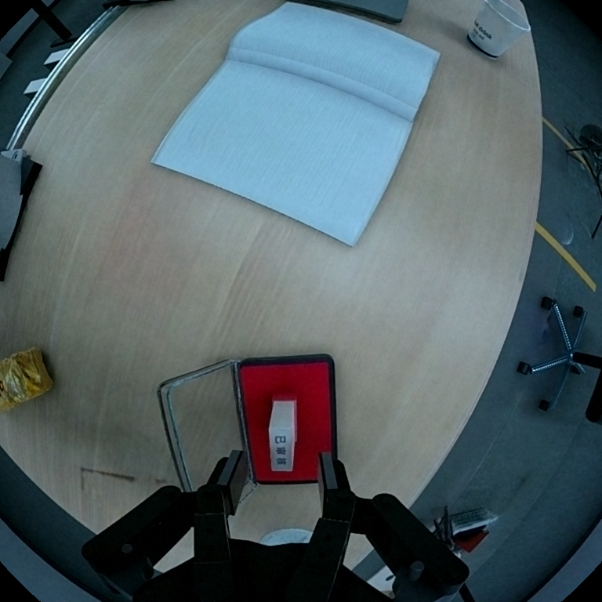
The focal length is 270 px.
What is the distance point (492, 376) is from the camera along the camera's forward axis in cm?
93.3

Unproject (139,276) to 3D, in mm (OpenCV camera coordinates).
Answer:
(-149, -23, 222)

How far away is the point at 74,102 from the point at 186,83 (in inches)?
7.64

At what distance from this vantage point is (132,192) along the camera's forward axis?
0.220 meters

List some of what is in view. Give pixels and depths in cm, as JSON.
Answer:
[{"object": "office chair", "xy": [567, 352], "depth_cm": 80.7}, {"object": "rectangular stamp", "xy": [279, 451], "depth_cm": 15.4}, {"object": "golden snack packet", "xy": [28, 378], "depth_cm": 18.6}, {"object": "open white notebook", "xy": [325, 92], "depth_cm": 21.4}, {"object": "white paper cup", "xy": [485, 51], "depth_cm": 20.3}]

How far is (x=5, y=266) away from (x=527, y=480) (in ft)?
7.126

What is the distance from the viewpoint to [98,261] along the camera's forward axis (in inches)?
8.74

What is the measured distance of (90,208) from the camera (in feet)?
0.723

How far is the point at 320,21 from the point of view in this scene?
0.206 m

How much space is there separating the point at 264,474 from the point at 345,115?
13.57 inches

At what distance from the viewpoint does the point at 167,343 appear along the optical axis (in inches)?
8.82

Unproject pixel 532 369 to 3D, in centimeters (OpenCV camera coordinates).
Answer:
(97.9, 29.0, 84.3)

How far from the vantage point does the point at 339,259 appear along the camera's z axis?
0.222 metres

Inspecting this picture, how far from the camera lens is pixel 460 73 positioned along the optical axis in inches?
8.48

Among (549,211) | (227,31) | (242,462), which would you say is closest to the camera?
(242,462)

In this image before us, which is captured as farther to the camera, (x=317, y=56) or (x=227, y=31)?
(x=227, y=31)

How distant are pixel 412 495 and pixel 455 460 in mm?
1038

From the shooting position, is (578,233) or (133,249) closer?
(133,249)
